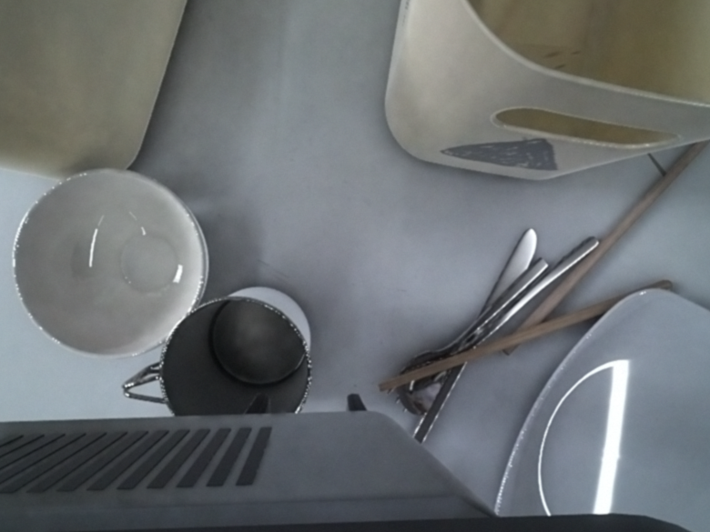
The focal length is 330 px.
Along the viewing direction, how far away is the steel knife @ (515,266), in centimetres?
Its depth is about 27.1 cm.
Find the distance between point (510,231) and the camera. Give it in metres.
Close to 0.272 m.
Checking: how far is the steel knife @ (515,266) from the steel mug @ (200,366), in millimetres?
They're about 245 mm apart.
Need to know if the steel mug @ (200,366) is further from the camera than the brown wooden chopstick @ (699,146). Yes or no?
no
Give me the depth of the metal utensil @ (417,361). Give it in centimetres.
I'd estimate 26.4 cm.
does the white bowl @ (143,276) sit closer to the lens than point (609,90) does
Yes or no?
no
